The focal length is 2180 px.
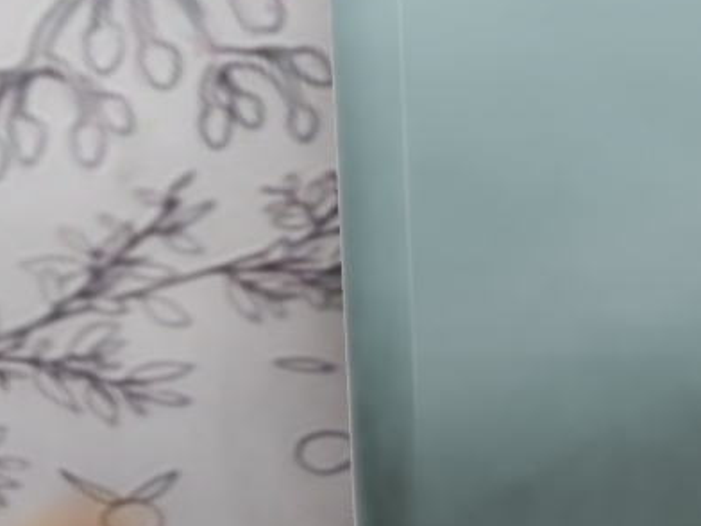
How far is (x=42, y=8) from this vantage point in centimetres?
19.9

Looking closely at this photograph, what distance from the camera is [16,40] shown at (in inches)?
7.92

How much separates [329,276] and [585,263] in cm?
5.7

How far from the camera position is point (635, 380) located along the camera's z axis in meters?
0.166

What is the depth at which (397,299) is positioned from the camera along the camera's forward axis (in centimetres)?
16.3

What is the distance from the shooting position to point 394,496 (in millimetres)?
174

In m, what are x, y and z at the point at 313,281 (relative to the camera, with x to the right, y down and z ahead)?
(-0.004, 0.002, 0.214)

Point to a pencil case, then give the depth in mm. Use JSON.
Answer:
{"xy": [648, 442], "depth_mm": 169}

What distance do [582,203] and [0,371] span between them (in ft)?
0.279

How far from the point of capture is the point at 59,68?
20.3cm

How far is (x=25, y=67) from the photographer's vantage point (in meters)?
0.203

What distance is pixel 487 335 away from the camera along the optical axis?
16.4cm

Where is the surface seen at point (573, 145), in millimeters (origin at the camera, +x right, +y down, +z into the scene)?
(16, -8, 155)
